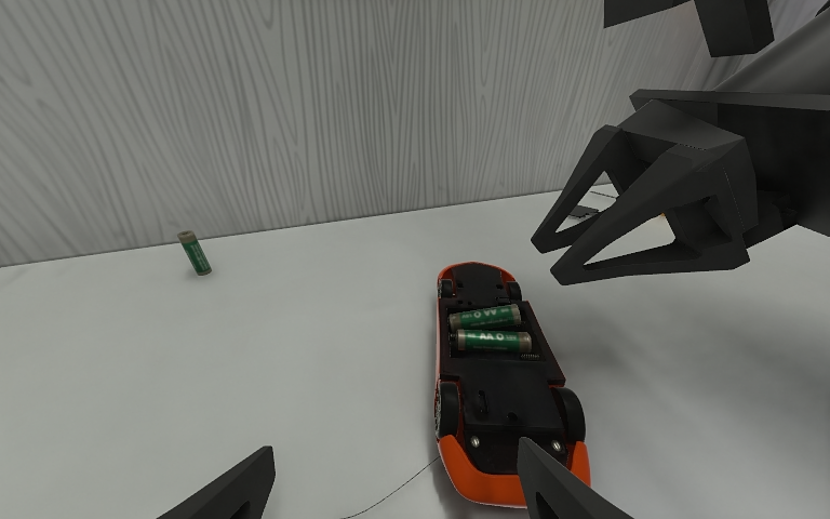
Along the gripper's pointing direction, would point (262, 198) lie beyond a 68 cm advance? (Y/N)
N.
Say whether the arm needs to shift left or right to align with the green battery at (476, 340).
Easy: right.
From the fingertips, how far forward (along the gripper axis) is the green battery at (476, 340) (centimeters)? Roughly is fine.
About 9 cm along the axis.
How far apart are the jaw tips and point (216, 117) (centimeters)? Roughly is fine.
Estimated at 40 cm.
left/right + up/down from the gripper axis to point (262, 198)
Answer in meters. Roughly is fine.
It's 0.20 m to the left and 0.10 m up in the gripper's frame.
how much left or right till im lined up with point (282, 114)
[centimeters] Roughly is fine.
Looks like 16 cm to the left.
